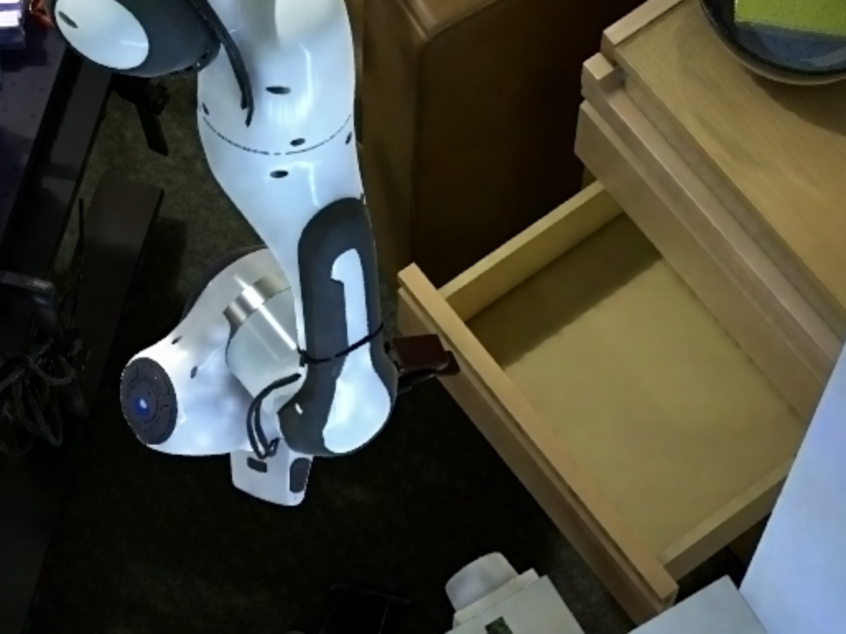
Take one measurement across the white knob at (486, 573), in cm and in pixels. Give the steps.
Physical size ≈ 5.8 cm
Endpoints: (449, 596), (508, 561)
Size in pixels = √((508 - 449)² + (596 - 561)²) = 69 px
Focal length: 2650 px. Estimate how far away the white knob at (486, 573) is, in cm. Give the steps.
Depth = focal length · physical size / size in pixels = 2650 · 5.8 / 69 = 222.8 cm
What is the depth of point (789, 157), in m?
2.253
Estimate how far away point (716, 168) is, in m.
2.260
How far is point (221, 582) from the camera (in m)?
2.888
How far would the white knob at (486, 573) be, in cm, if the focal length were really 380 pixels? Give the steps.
Depth = focal length · physical size / size in pixels = 380 · 5.8 / 69 = 31.9 cm
